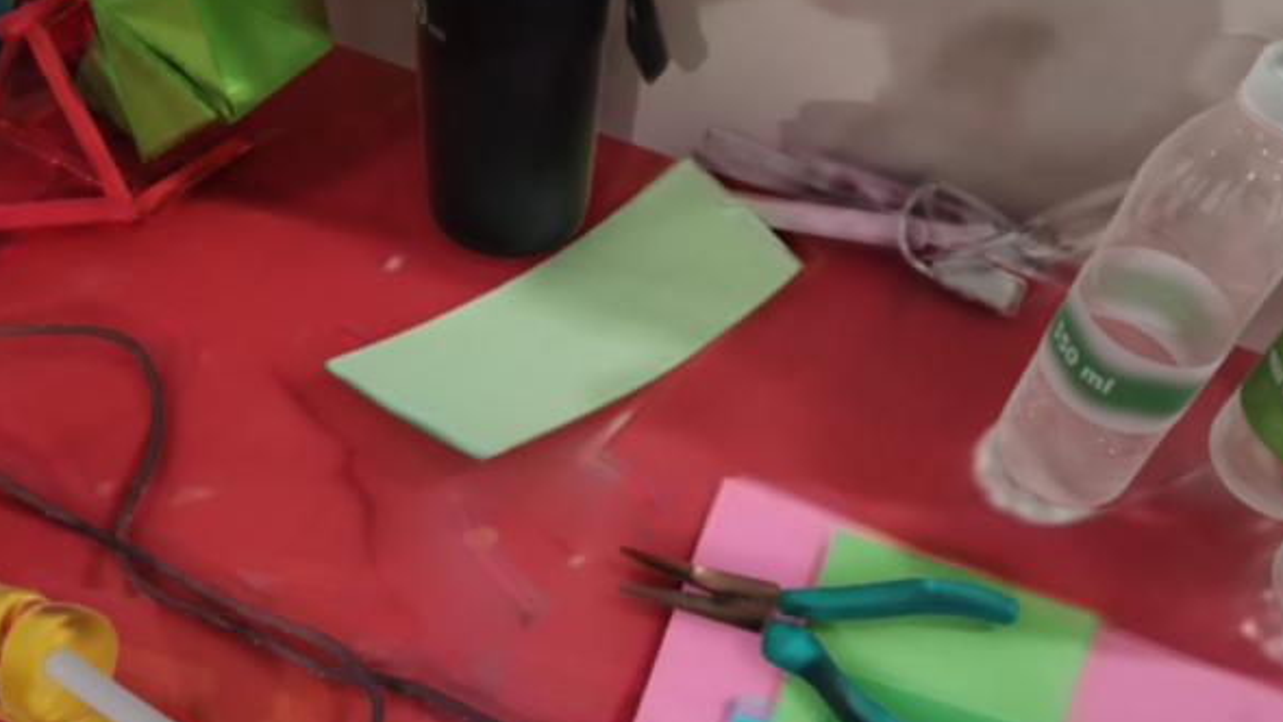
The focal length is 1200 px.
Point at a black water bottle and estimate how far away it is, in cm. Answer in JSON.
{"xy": [520, 114], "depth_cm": 50.1}
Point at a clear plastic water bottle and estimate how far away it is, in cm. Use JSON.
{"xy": [1181, 238], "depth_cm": 41.0}
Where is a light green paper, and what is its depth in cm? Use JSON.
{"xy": [522, 355], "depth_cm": 52.8}
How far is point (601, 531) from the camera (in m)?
0.485
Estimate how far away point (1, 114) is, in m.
0.579
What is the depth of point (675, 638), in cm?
45.4
